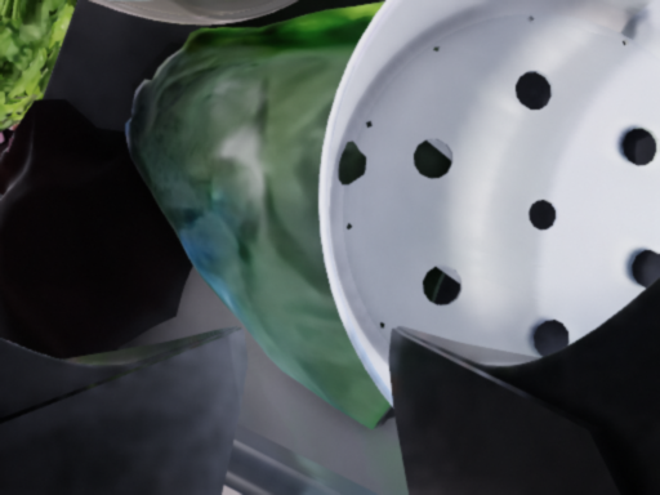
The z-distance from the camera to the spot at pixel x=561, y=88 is 0.226 m.
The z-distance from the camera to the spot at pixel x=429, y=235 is 0.220 m.
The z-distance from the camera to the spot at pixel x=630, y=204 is 0.228 m.
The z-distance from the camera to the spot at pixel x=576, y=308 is 0.225 m.
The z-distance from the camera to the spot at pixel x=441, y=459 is 0.077 m.
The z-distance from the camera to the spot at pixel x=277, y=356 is 0.247 m.
